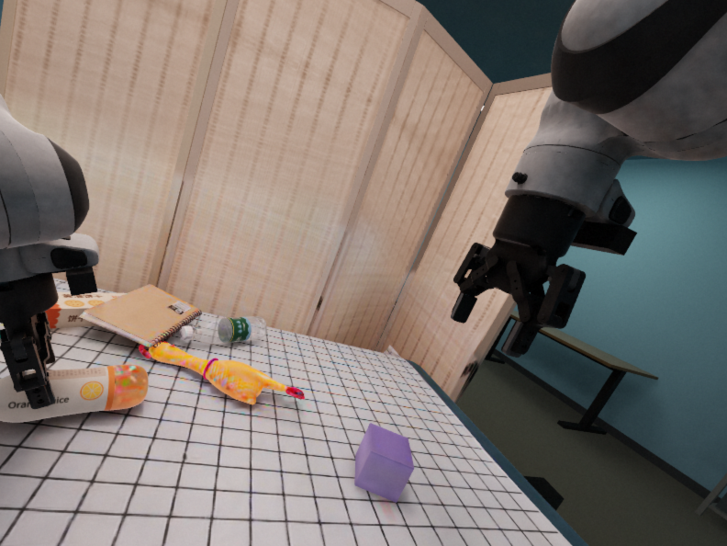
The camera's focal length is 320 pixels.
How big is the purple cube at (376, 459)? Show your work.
Physical size ≈ 10.2 cm
Endpoints: (357, 451), (411, 474)
Size in pixels = √((411 - 357)² + (474 - 451)²) = 59 px
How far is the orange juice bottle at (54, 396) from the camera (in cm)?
41.7
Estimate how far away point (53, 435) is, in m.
0.410
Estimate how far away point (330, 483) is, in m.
0.493
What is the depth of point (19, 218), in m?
0.247
